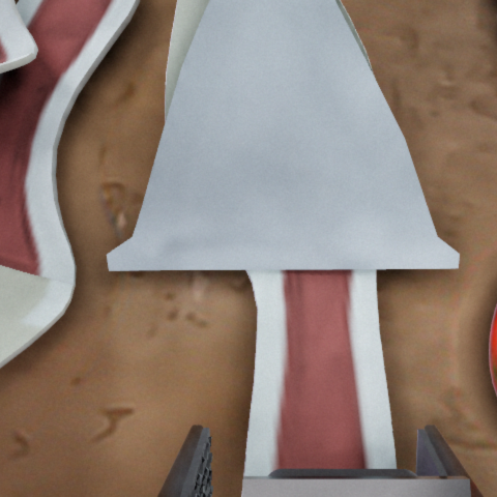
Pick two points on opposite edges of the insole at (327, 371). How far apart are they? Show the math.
True size ≈ 4.7 cm
Edges: (254, 373), (385, 370)
Apparent size = √((385 - 254)² + (373 - 370)²) = 131 px
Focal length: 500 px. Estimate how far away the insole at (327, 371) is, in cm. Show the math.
Depth = focal length × true size / apparent size = 500 × 4.7 / 131 = 17.9 cm
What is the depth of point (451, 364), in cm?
19.6
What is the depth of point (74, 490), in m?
0.187
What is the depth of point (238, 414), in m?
0.193
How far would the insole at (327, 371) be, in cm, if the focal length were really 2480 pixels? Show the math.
Depth = focal length × true size / apparent size = 2480 × 4.7 / 131 = 89.0 cm
